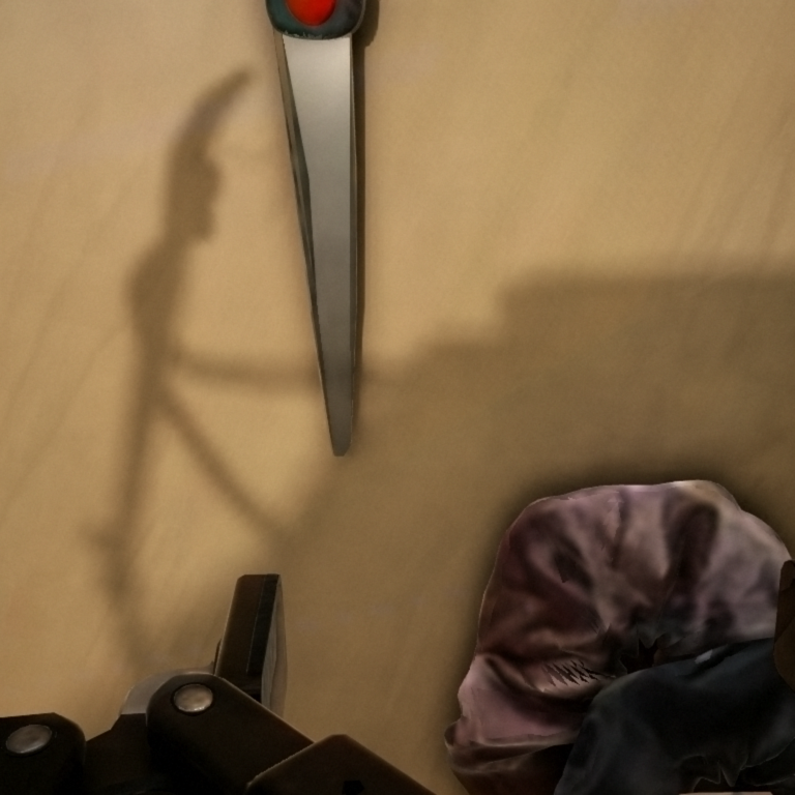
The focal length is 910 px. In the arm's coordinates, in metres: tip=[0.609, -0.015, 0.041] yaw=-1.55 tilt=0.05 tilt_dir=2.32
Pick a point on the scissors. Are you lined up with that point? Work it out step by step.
Scissors: pixel (326, 75)
Where the gripper would land: (490, 469)
Offset right in the picture ≈ -0.038 m
Offset up in the picture ≈ 0.094 m
Picture right, in the arm's axes = (cos(yaw), sin(yaw)) = (cos(-1.55), sin(-1.55)) = (0.021, -1.000)
Picture up, in the arm's axes = (-sin(yaw), cos(yaw)) = (1.000, 0.021)
Move = offset right * picture right + offset up * picture up = -0.038 * (0.021, -1.000) + 0.094 * (1.000, 0.021) = (0.093, 0.040) m
New position = tip + move = (0.609, -0.015) + (0.093, 0.040) = (0.702, 0.025) m
Distance to move = sqrt(0.093^2 + 0.040^2) = 0.101 m
Lined up (within 0.02 m)? 0.101 >= 0.02, so no
